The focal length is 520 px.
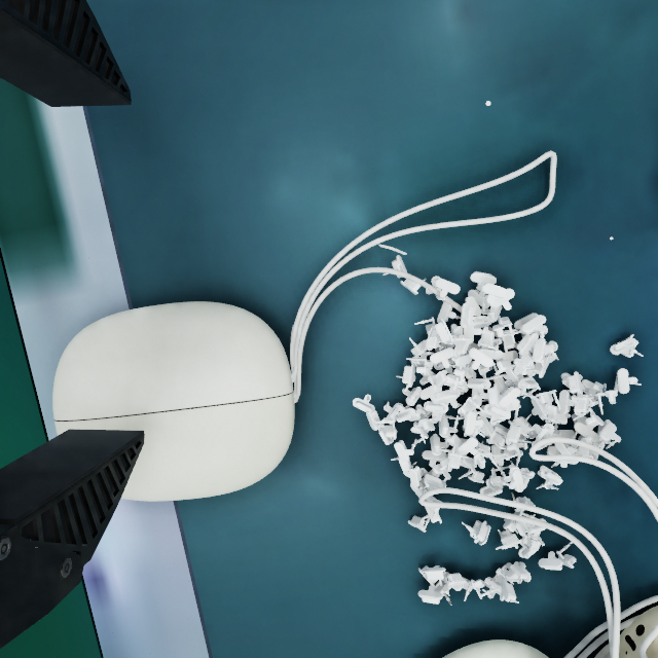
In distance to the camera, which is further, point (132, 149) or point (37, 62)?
point (132, 149)

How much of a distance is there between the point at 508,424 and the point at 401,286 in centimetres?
8.1

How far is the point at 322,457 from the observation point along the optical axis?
245 mm

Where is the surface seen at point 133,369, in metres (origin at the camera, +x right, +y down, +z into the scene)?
(-0.081, 0.017, 0.214)

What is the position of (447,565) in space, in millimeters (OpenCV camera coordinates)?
(57, 114, 247)

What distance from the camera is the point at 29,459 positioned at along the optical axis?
15.2 cm

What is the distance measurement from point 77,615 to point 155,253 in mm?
187

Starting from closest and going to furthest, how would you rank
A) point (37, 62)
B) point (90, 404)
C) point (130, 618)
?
point (37, 62) < point (90, 404) < point (130, 618)

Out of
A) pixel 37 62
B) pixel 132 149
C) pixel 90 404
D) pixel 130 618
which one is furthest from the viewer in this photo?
pixel 130 618

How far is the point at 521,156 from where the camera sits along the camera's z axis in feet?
0.735

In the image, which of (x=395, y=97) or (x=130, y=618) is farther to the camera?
(x=130, y=618)

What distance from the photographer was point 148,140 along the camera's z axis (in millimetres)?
234

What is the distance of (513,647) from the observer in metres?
0.232

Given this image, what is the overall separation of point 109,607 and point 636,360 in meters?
0.278

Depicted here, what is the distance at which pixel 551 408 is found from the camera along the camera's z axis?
0.736 feet

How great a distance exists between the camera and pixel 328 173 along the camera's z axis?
0.230m

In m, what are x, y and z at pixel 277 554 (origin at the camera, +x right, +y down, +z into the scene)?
(-0.025, 0.111, 0.253)

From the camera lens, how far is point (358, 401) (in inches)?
9.34

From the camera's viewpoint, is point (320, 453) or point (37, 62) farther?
point (320, 453)

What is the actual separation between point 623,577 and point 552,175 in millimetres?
188

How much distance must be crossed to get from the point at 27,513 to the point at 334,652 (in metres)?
0.196

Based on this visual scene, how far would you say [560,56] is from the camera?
21.8cm

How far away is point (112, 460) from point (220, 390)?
0.065 meters
